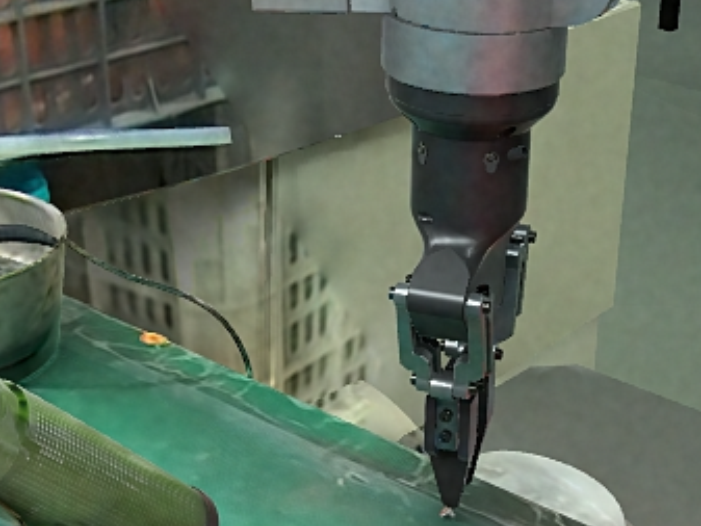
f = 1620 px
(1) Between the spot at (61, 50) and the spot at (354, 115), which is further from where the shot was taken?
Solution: the spot at (354, 115)
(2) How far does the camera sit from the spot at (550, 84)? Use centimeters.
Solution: approx. 63.1 centimetres
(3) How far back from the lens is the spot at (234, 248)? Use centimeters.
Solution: approx. 127.1 centimetres
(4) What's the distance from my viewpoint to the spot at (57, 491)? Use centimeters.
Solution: approx. 56.2 centimetres
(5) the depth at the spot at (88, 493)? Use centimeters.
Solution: approx. 57.2 centimetres
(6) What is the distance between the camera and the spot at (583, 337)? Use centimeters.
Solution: approx. 172.5 centimetres
